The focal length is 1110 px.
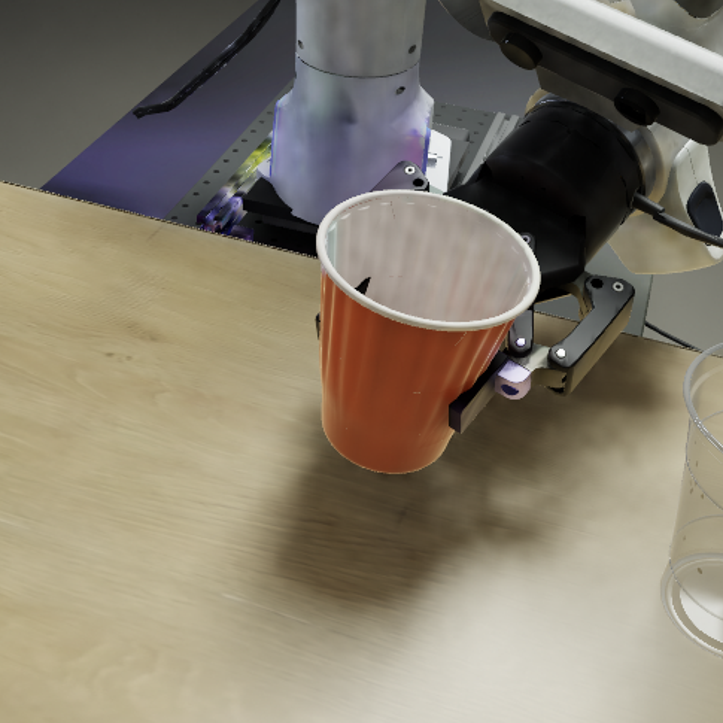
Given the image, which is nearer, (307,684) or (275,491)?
(307,684)

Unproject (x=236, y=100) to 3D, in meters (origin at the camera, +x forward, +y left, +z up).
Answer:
(1.297, 0.147, 0.307)

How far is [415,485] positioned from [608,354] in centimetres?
17.1

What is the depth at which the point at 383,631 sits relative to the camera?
496mm

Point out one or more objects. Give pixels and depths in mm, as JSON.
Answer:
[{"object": "orange cup", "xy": [403, 355], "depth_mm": 468}]

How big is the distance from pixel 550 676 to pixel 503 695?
0.080ft

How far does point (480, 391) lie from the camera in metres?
0.503

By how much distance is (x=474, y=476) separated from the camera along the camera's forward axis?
57.9cm

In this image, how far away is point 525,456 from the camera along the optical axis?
0.593 metres

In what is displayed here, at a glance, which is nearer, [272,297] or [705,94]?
[705,94]

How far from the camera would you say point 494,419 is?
61.5cm

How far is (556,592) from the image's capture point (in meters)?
0.521

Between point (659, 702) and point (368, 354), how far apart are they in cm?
19.2

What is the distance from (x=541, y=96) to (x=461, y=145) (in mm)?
564

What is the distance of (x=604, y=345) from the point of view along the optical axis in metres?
0.528

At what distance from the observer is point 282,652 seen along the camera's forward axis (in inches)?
19.04

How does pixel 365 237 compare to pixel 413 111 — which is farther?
pixel 413 111

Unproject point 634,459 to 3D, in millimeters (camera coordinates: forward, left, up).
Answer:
(597, -145, -52)
